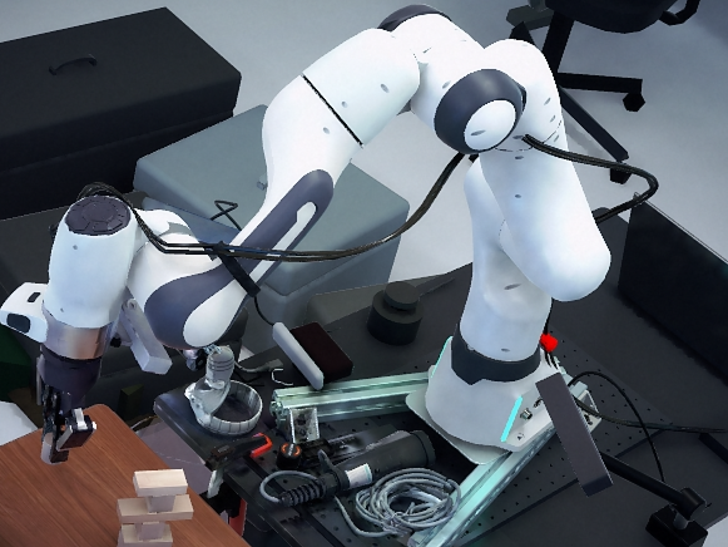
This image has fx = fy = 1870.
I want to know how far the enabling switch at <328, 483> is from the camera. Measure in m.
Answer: Roughly 2.5 m.
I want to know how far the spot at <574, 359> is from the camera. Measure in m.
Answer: Roughly 2.9 m.
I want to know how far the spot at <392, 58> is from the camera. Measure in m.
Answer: Roughly 2.1 m.
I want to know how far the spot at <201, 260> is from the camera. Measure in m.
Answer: Roughly 2.1 m.
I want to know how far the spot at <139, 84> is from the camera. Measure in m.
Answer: Roughly 3.9 m.
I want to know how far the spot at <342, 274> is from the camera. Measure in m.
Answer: Roughly 3.9 m.
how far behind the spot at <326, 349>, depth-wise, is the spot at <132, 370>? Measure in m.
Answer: Estimated 0.8 m.
